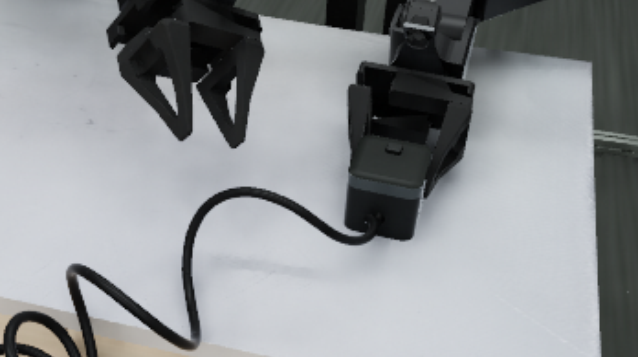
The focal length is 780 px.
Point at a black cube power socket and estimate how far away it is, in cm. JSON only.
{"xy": [391, 165], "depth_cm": 62.0}
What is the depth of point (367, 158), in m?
0.625
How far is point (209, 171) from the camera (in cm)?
69.4
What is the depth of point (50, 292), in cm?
57.6
